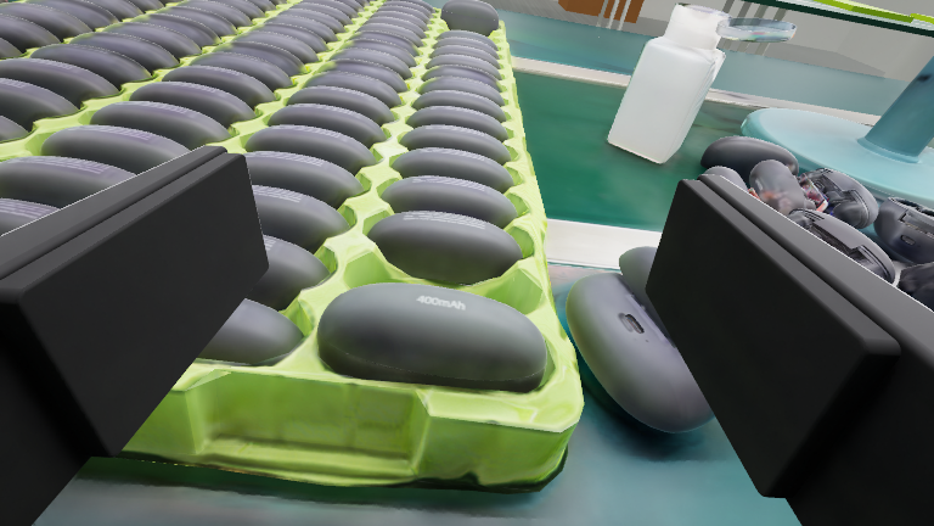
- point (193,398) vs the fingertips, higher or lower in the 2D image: lower
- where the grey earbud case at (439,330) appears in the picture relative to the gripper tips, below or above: below
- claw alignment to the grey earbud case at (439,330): left: 1 centimetre; down: 4 centimetres
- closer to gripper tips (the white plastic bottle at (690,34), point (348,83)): point (348,83)
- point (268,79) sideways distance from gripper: left: 14 centimetres
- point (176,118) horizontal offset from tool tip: left: 15 centimetres
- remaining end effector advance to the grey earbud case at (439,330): 2 centimetres
